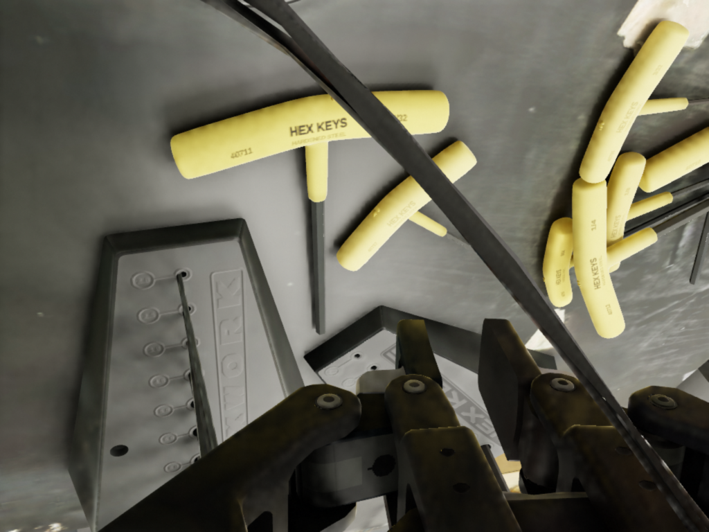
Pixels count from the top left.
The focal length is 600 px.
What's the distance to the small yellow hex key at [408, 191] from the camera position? 264 millimetres.
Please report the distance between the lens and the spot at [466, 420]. 416 millimetres.
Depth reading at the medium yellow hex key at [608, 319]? 344 millimetres.
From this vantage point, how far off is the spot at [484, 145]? 272 millimetres.
